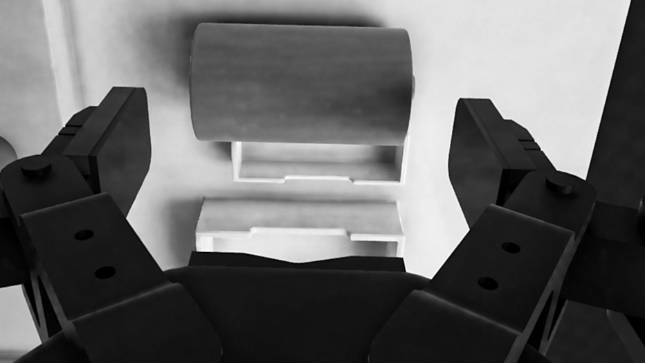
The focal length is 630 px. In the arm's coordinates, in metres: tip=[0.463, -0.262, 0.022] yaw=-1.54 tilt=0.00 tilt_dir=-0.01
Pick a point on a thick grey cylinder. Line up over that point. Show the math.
Thick grey cylinder: at (331, 99)
Going straight down, the gripper lands at: (301, 110)
Gap right in the image ≈ 0.008 m
Gap up in the image ≈ 0.003 m
Image right, in the arm's axes = (cos(yaw), sin(yaw)) = (cos(-1.54), sin(-1.54)) = (0.031, -1.000)
Image up, in the arm's axes = (-sin(yaw), cos(yaw)) = (1.000, 0.031)
Move = gap right × image right + gap up × image up = 0.008 × (0.031, -1.000) + 0.003 × (1.000, 0.031) = (0.003, -0.008) m
Target = tip + move = (0.463, -0.262) + (0.003, -0.008) = (0.466, -0.270) m
Distance to move = √(0.003² + (-0.008)²) = 0.009 m
Already lined up (within 0.02 m)? 0.009 < 0.02, so yes
